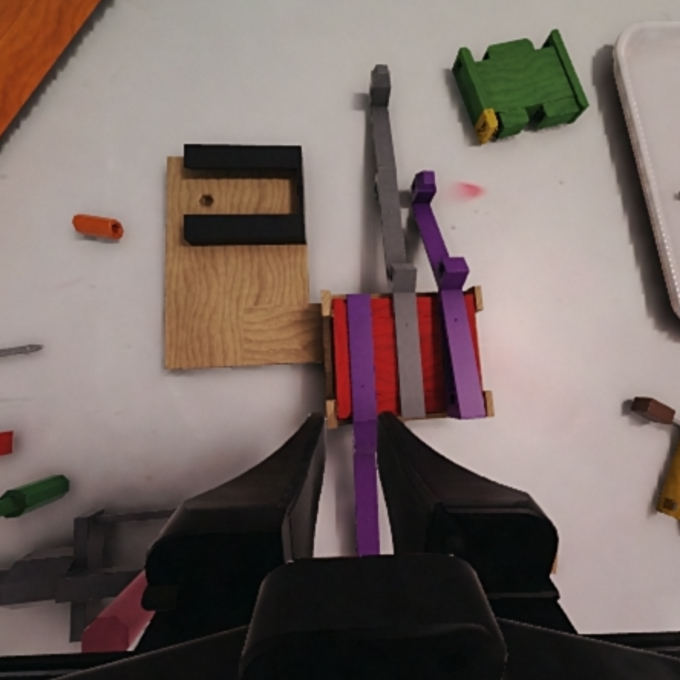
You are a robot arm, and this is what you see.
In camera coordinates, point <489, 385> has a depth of 187 millimetres.
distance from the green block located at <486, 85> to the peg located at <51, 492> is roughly 394 millimetres
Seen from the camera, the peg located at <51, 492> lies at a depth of 161 millimetres.
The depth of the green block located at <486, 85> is 209 millimetres.
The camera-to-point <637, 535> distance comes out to 172 millimetres.
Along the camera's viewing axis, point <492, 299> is 197 millimetres out.
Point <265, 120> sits 215 millimetres from the camera.
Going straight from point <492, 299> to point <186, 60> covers 288 millimetres.
